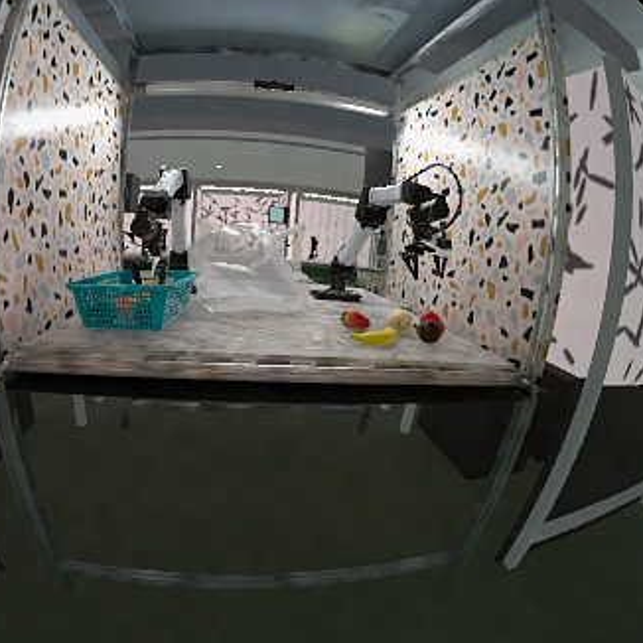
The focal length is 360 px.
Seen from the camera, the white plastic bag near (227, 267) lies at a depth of 99.3 centimetres.
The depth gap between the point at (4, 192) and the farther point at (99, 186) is 60.8 centimetres.
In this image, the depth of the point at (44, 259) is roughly 73.7 centimetres.
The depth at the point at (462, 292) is 116.0 centimetres.
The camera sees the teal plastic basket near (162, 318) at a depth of 71.5 centimetres.
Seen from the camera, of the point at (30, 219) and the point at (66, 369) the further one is the point at (30, 219).
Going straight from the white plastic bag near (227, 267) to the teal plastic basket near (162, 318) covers 32.3 centimetres.
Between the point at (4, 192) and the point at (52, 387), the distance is 44.1 centimetres.
